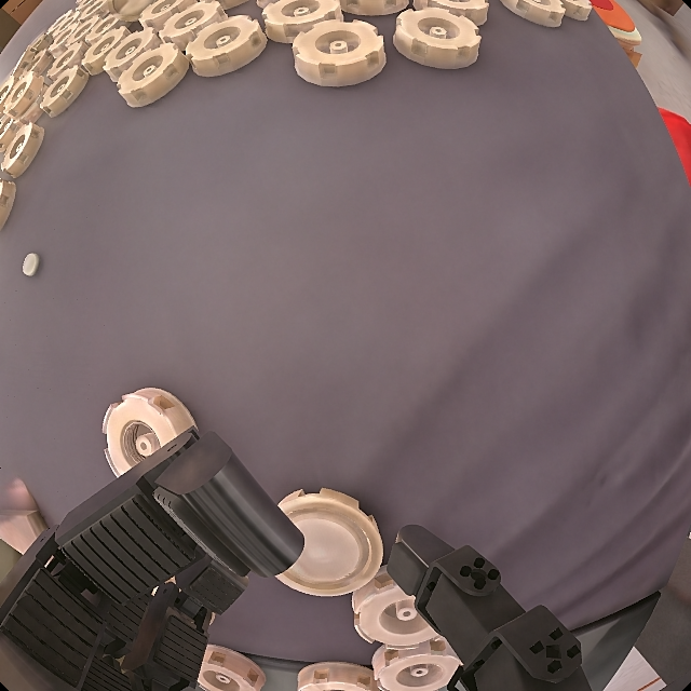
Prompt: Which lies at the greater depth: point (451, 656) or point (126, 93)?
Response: Point (126, 93) lies farther out.

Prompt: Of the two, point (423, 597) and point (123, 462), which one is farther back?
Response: Point (123, 462) is the farther one.

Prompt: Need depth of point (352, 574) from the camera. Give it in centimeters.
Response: Roughly 14.7 cm from the viewpoint.

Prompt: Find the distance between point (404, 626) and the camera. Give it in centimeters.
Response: 14.8 cm from the camera.

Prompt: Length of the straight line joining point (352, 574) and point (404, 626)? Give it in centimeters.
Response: Roughly 5.8 cm.

